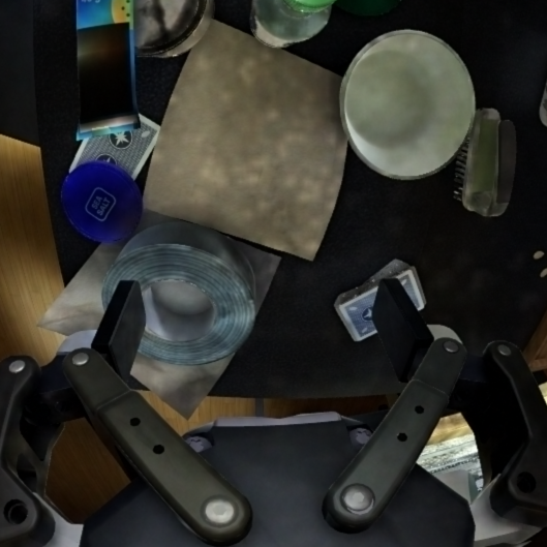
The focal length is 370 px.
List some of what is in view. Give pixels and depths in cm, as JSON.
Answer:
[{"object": "green cap bottle", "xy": [267, 13], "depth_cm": 16.5}, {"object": "brown paper sheet", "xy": [275, 127], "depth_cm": 30.1}, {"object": "bowl", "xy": [381, 110], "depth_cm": 29.3}, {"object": "blue round lid", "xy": [117, 209], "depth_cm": 32.5}]

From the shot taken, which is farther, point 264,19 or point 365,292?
point 365,292

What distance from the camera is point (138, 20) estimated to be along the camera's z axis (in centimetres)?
19.4

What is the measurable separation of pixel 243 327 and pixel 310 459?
0.948ft

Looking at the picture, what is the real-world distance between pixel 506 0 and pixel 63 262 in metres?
0.549

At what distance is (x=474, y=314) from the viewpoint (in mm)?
448

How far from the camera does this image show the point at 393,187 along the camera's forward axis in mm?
343

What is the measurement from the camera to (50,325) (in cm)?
38.5

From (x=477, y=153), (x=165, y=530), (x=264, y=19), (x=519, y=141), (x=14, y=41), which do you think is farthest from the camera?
(x=14, y=41)

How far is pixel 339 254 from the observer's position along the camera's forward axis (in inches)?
14.92

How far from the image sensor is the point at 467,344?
0.479 meters

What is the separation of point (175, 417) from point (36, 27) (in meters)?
1.763

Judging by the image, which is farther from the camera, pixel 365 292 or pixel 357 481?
pixel 365 292

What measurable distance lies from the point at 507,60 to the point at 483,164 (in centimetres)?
11.6

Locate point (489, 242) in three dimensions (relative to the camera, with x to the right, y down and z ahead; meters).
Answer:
(0.259, -0.030, 0.388)

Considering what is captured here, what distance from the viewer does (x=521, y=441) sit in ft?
0.242

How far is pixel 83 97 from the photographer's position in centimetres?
20.5

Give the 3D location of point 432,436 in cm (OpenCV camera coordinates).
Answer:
(26.3, 27.1, 52.9)
